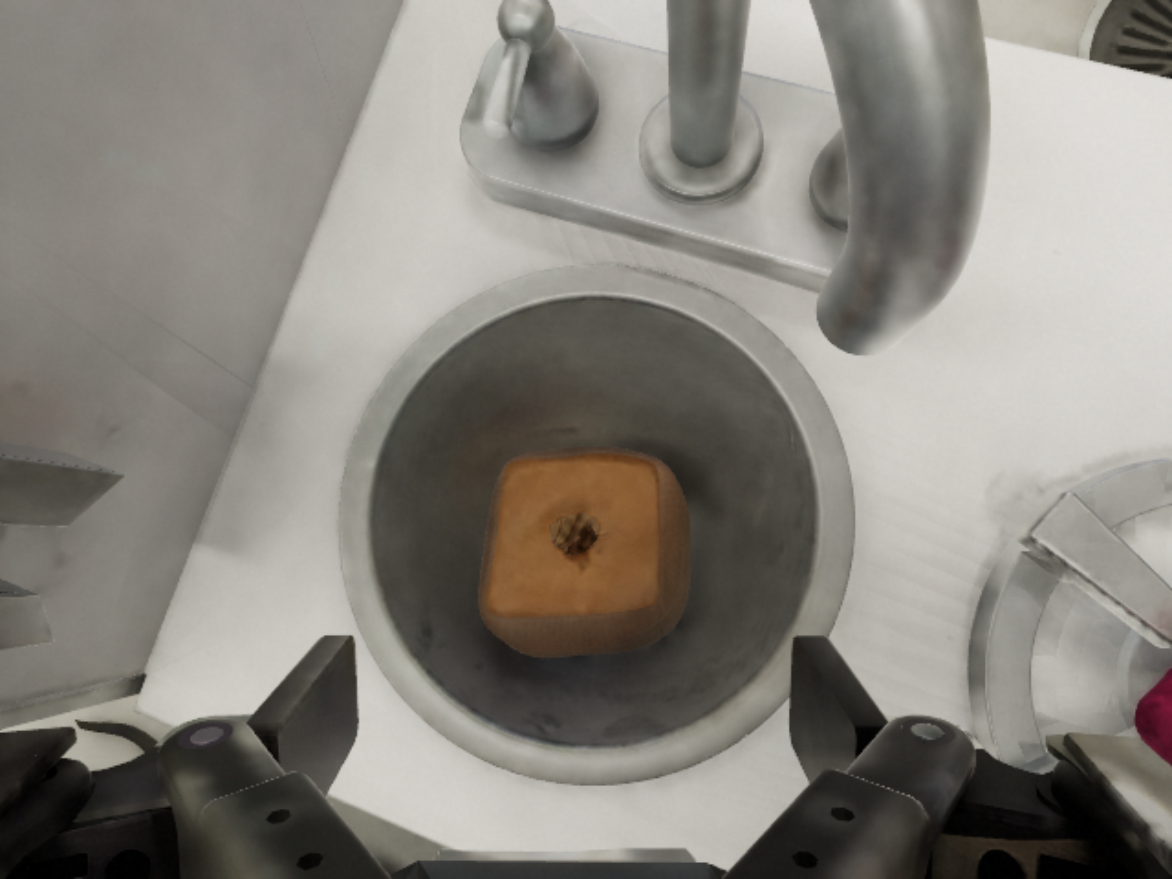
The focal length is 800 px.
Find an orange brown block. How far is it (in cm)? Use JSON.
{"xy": [552, 555], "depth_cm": 25.8}
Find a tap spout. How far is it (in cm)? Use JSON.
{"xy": [894, 169], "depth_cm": 10.9}
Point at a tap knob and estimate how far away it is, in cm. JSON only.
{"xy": [557, 88], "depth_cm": 23.1}
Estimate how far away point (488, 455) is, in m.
0.309
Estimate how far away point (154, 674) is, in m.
0.268
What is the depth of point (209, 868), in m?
0.086
